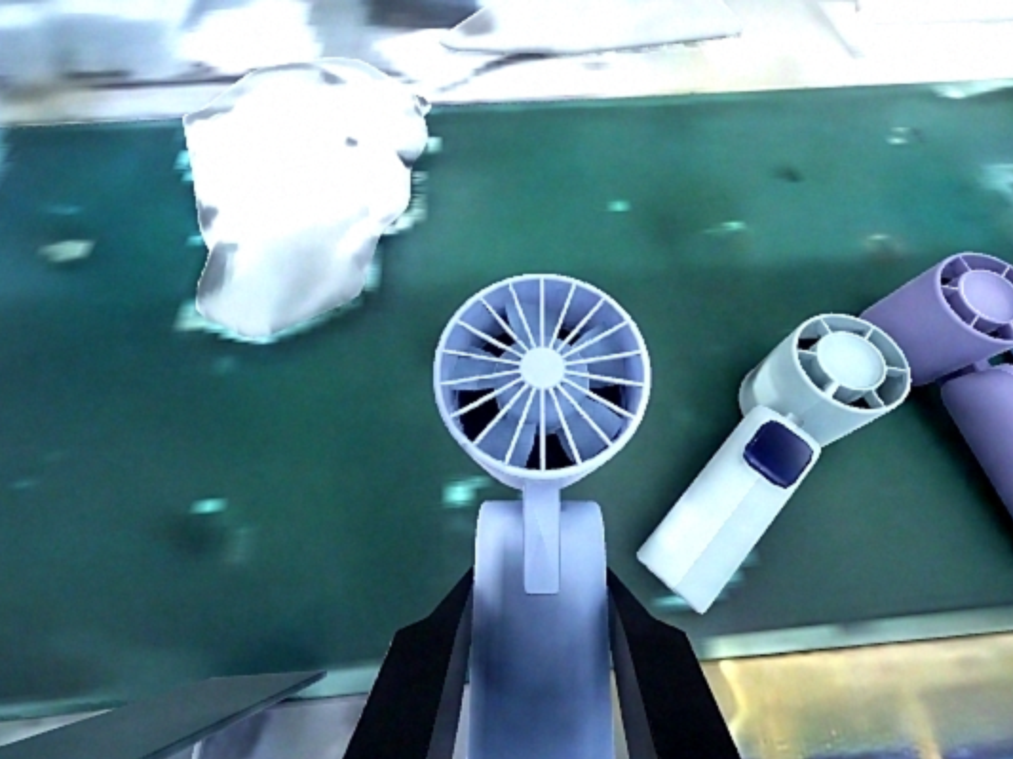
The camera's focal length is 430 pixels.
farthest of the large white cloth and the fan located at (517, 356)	large white cloth
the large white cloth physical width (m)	0.145
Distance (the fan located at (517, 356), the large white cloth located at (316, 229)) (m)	0.232
